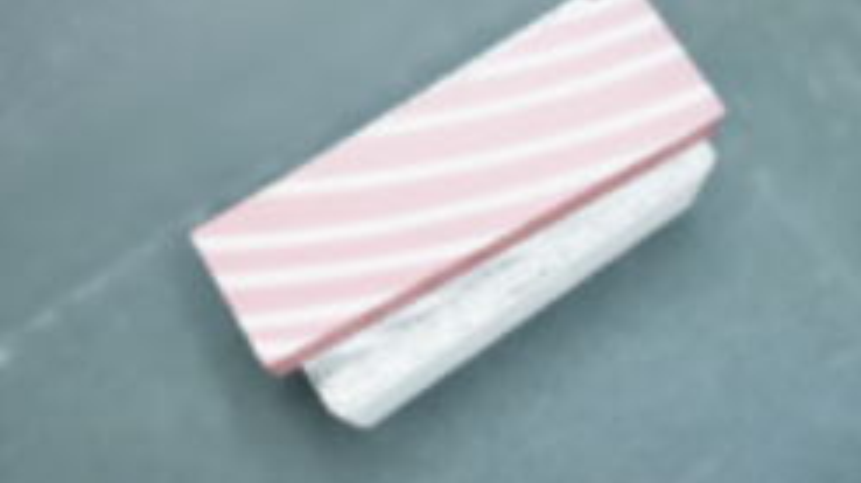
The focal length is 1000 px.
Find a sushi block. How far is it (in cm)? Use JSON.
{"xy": [386, 369], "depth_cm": 14.5}
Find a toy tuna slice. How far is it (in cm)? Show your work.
Location: (407, 190)
Opposite edges: (231, 304), (682, 51)
Size in the image = sqrt((682 - 231)^2 + (304 - 51)^2) = 517 px
Actual size: about 7.4 cm
Depth = focal length * actual size / size in the image = 1000 * 7.4 / 517 = 14.3 cm
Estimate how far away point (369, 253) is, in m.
0.14
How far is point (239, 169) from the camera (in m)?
0.18
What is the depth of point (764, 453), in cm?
16.3
